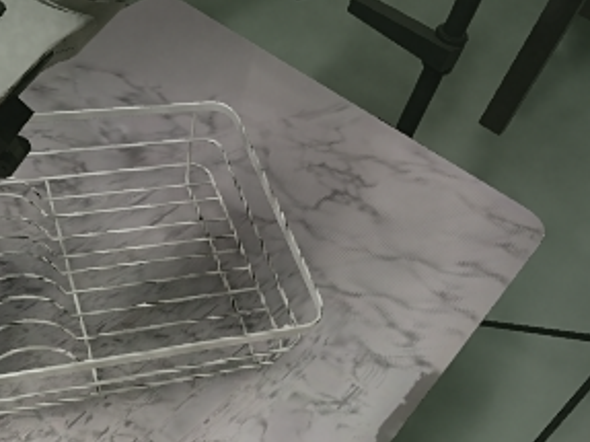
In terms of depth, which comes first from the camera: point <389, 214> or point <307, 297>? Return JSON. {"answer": "point <307, 297>"}
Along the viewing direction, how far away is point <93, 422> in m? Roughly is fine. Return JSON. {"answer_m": 0.65}
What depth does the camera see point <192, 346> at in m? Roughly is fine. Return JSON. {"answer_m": 0.62}
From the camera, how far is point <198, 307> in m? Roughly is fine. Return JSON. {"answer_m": 0.77}
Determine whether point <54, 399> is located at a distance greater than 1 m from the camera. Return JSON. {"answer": false}
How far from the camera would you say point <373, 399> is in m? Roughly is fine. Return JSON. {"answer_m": 0.75}
